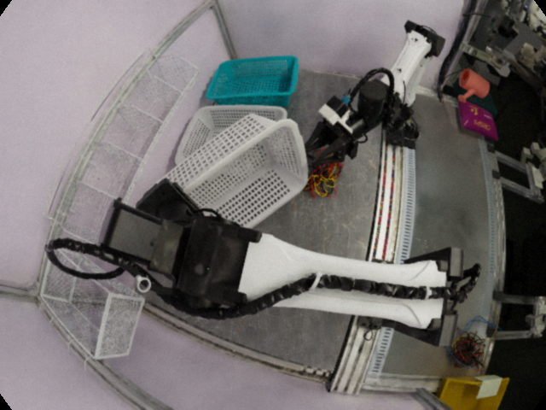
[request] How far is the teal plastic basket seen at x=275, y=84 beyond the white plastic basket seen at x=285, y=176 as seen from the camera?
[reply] 31.9 cm
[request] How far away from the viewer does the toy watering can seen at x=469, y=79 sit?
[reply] 62.8 cm
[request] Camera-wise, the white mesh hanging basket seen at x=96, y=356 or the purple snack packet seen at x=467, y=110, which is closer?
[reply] The white mesh hanging basket
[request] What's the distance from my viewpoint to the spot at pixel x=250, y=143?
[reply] 35.0 cm
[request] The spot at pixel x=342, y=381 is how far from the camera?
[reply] 49.7 cm
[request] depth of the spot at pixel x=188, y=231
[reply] 22.2 cm
